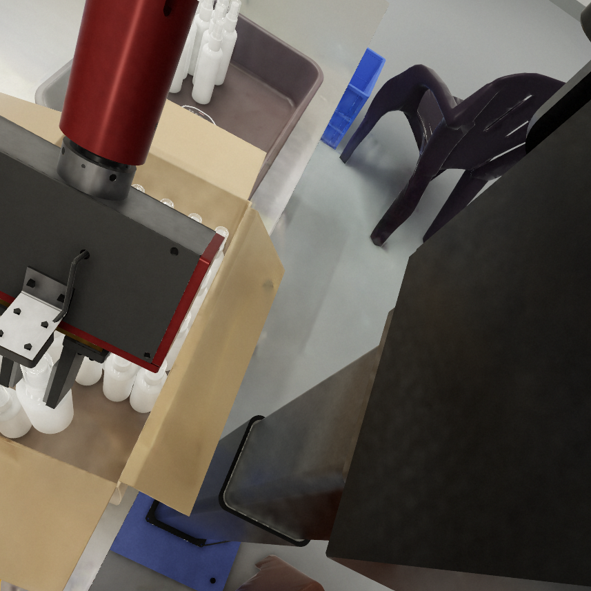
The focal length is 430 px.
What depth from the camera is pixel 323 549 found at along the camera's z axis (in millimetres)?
1391

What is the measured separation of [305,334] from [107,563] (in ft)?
3.549

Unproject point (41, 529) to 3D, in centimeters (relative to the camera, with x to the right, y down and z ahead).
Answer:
(-22.1, 20.4, 32.8)

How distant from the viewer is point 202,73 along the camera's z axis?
2.872 feet

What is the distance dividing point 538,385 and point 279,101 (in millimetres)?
966

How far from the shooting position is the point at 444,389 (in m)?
0.261

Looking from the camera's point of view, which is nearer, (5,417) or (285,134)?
(5,417)

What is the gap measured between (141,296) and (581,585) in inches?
8.54

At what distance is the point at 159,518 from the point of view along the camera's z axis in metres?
1.145

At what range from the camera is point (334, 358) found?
1788 millimetres

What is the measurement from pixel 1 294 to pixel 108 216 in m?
0.087

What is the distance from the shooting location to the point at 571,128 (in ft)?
1.008

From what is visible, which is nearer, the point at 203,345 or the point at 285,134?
the point at 203,345

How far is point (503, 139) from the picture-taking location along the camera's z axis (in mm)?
1888

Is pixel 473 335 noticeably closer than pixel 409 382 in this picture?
Yes

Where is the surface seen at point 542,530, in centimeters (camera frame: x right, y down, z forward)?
(8.8, 8.6, 15.8)

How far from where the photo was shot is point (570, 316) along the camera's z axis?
0.691 ft
